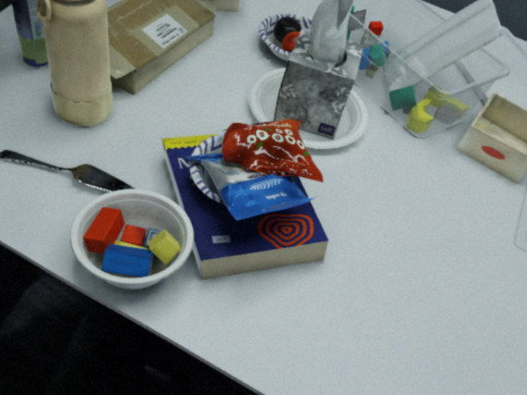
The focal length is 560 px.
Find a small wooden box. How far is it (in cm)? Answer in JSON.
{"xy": [512, 129], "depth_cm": 109.9}
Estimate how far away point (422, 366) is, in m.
0.755
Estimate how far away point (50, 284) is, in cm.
159.5
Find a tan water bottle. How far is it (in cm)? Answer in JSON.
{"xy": [71, 41], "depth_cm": 78.9}
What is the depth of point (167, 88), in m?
1.011
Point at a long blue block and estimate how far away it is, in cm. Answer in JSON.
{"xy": [129, 260], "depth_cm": 70.7}
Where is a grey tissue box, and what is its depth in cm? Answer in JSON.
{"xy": [325, 83], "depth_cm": 91.9}
